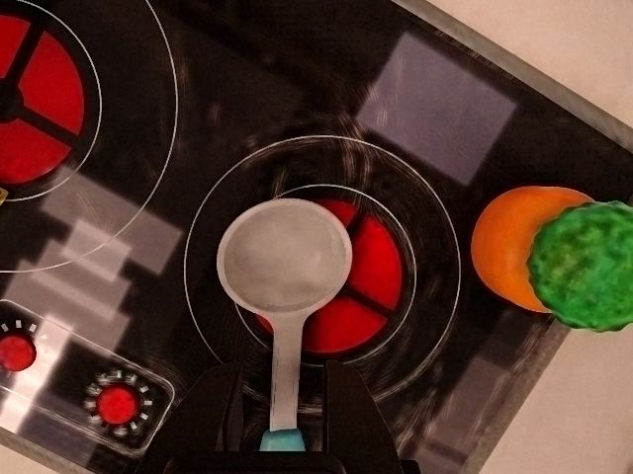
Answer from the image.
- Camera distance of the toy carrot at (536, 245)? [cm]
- about 10.9 centimetres
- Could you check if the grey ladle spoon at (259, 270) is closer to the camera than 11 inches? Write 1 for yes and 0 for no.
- 1
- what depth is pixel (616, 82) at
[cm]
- about 14.6 centimetres
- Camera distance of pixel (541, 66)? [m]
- about 0.145 metres
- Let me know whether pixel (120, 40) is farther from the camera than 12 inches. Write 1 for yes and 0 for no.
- 0
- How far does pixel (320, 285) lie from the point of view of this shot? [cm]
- about 14.0 centimetres
